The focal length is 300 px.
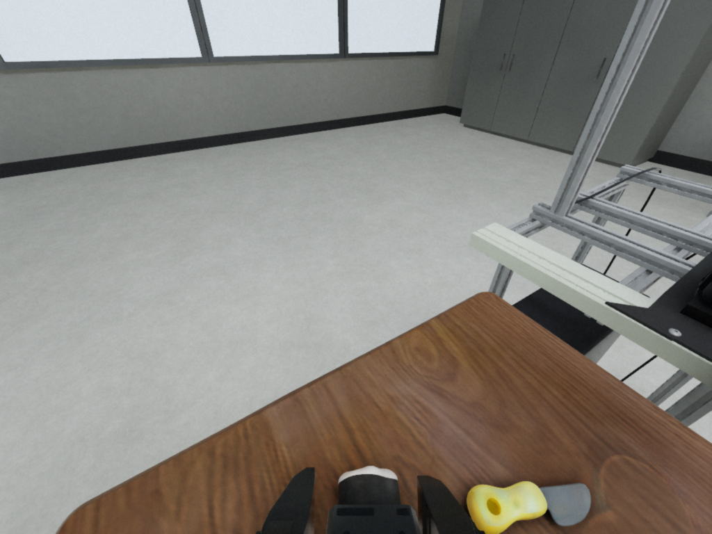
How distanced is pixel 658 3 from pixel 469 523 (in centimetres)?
45.7

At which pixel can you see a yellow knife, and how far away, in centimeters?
(489, 506), 18.1 centimeters

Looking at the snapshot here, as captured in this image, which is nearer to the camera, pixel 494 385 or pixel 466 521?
pixel 466 521

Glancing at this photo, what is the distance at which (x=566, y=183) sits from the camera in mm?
404

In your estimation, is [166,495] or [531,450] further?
[531,450]

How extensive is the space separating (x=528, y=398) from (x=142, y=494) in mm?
287

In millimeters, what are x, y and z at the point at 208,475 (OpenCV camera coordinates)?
(-100, 141, 201)

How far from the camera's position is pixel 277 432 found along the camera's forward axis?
223 mm

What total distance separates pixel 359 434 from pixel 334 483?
3.5 cm

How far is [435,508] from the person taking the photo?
0.418 feet

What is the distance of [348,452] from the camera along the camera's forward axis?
21.2cm

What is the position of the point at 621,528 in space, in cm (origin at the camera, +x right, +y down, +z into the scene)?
(16.0, 15.8, 18.0)

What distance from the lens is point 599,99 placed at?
34.3cm

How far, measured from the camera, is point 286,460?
8.19 inches

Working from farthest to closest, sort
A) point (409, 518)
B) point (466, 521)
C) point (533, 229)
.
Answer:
point (533, 229) > point (466, 521) > point (409, 518)

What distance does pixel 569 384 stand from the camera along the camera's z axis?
0.254 m

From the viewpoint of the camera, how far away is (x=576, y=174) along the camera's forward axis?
1.283ft

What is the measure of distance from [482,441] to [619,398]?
0.420 feet
